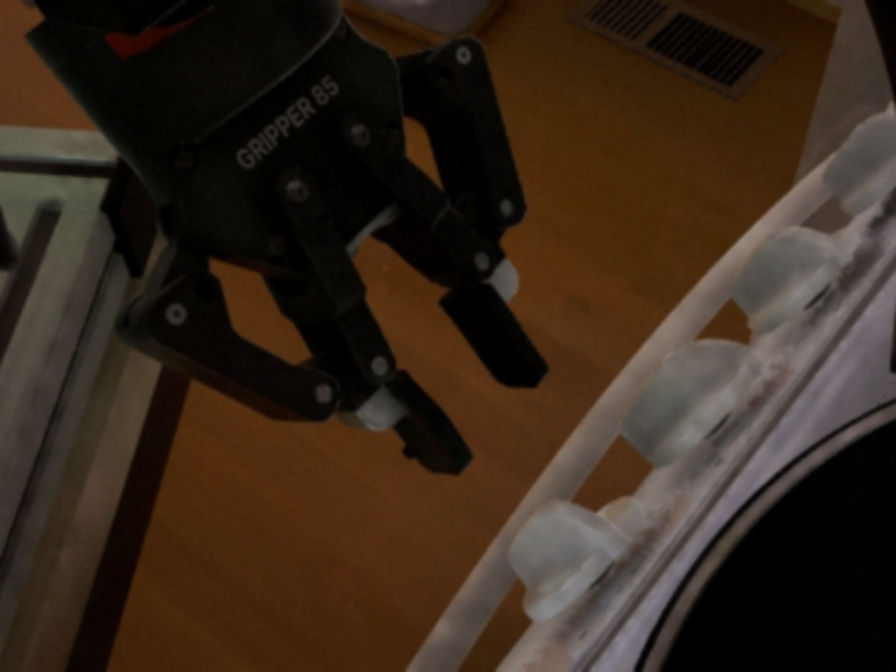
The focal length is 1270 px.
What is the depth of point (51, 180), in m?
0.438
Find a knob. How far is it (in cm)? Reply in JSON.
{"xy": [781, 258], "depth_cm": 45.8}
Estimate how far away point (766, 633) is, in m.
0.271
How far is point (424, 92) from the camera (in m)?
0.378
